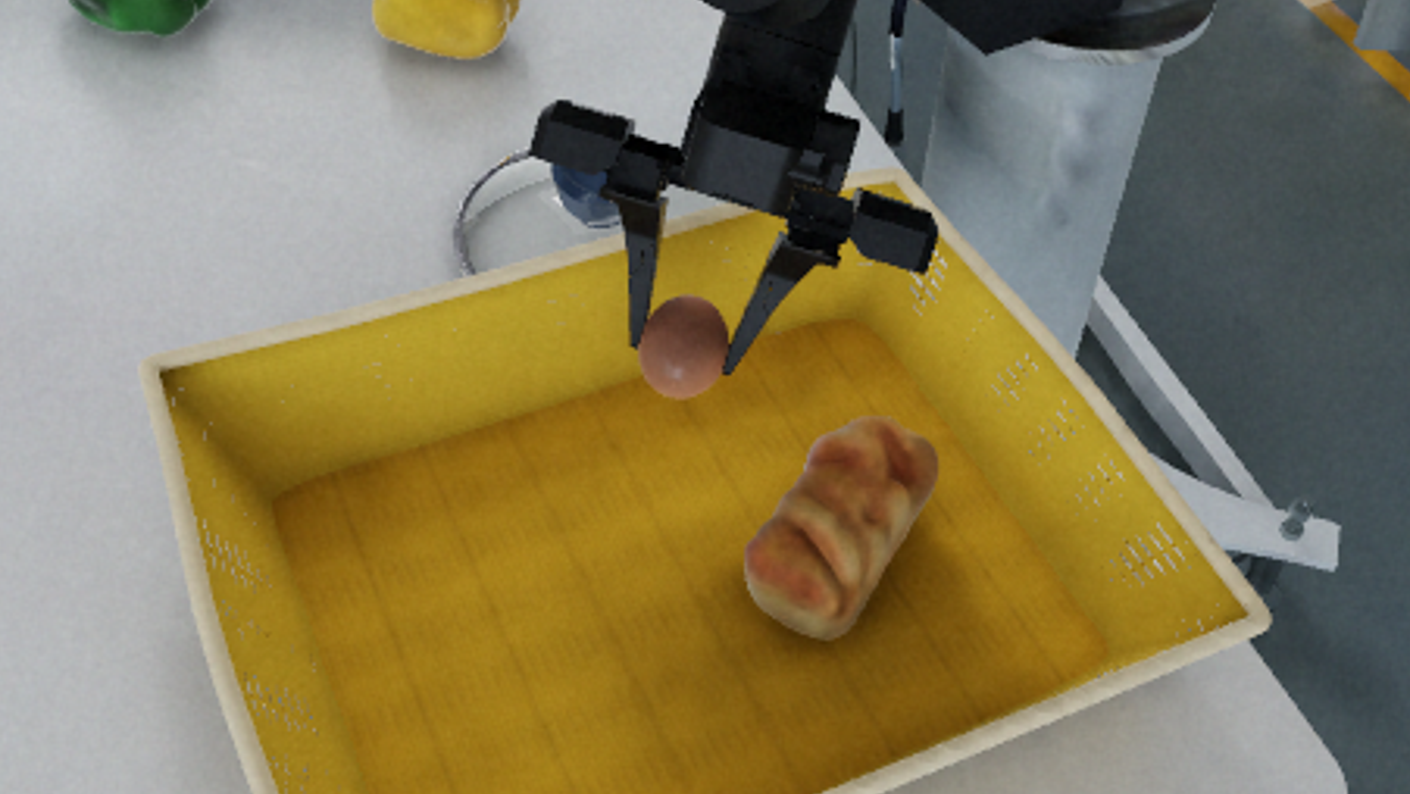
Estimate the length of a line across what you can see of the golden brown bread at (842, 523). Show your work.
Physical size ≈ 5.6 cm
Endpoints: (788, 491), (893, 554)
Size in pixels = √((893 - 788)² + (554 - 491)²) = 122 px
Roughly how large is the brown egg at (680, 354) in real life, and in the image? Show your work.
Physical size ≈ 5.1 cm
Endpoints: (667, 396), (700, 297)
Size in pixels = √((700 - 667)² + (396 - 297)²) = 104 px
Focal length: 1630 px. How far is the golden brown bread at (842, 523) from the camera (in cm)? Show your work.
Distance = focal length × physical size / size in pixels = 1630 × 5.6 / 122 = 74.8 cm
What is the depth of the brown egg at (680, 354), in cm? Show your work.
Distance = focal length × physical size / size in pixels = 1630 × 5.1 / 104 = 79.9 cm
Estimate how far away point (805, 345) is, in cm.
87.4
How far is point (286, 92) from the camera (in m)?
1.011
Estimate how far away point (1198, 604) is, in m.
0.721
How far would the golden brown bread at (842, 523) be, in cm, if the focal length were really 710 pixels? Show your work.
Distance = focal length × physical size / size in pixels = 710 × 5.6 / 122 = 32.6 cm
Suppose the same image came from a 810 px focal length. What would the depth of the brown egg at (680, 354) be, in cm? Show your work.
Distance = focal length × physical size / size in pixels = 810 × 5.1 / 104 = 39.7 cm
